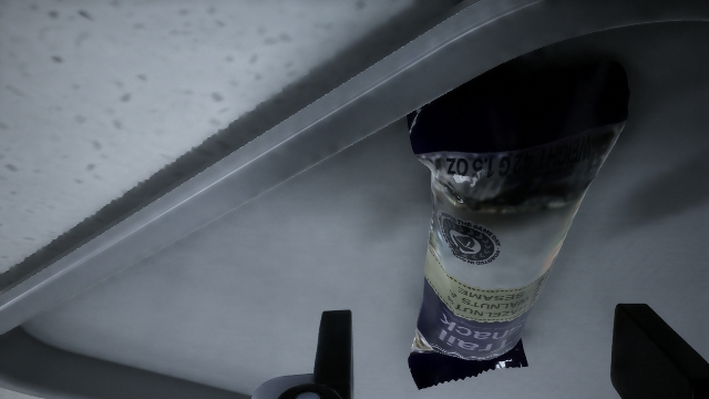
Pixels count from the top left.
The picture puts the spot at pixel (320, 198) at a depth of 0.18 meters.
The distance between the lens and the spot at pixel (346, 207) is 0.18 meters.
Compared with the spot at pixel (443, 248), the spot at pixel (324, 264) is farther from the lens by 0.04 meters.
